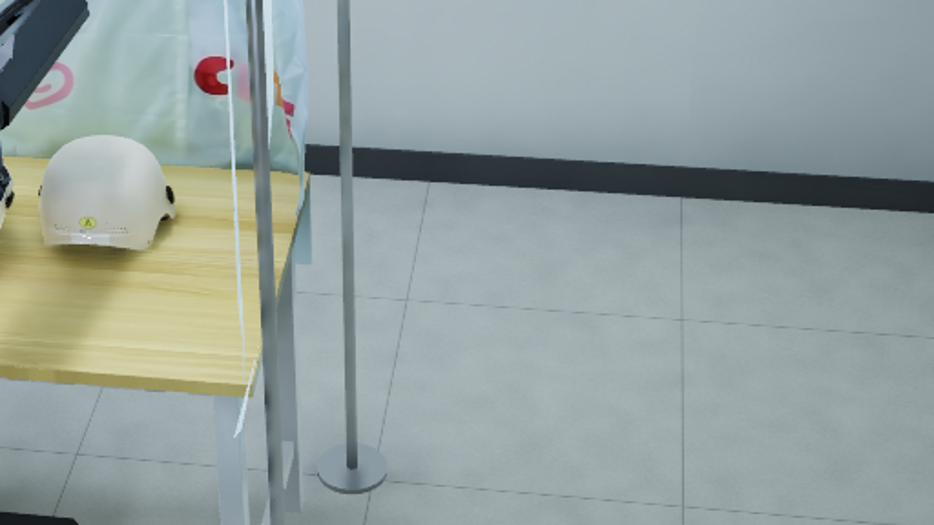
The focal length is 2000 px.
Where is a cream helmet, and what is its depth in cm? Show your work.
Location: (97, 201)
Endpoints: (38, 192), (172, 192)
Apparent size = 172 - 38 = 134 px
Real size ≈ 22.7 cm
Depth = focal length * real size / apparent size = 2000 * 22.7 / 134 = 338.8 cm
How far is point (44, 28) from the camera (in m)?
3.077
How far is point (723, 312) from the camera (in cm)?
436.3
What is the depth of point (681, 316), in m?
4.356
